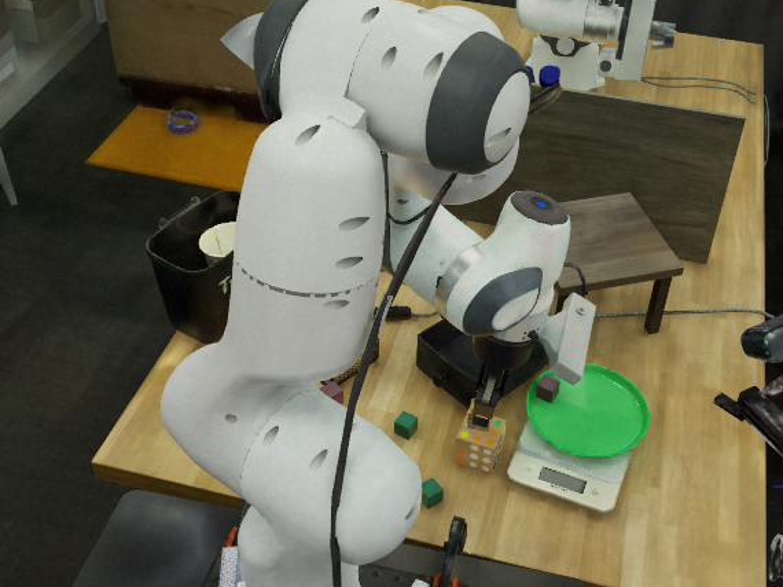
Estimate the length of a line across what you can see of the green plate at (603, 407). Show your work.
Real size: about 17.6 cm
Edges: (527, 410), (649, 410)
Apparent size = 649 - 527 = 122 px
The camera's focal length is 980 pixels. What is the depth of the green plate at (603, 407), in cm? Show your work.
Distance = focal length * real size / apparent size = 980 * 17.6 / 122 = 141.4 cm
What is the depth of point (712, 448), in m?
1.40
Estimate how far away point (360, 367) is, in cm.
73.3
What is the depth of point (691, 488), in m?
1.35
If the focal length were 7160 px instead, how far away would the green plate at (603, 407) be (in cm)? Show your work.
Distance = focal length * real size / apparent size = 7160 * 17.6 / 122 = 1032.9 cm
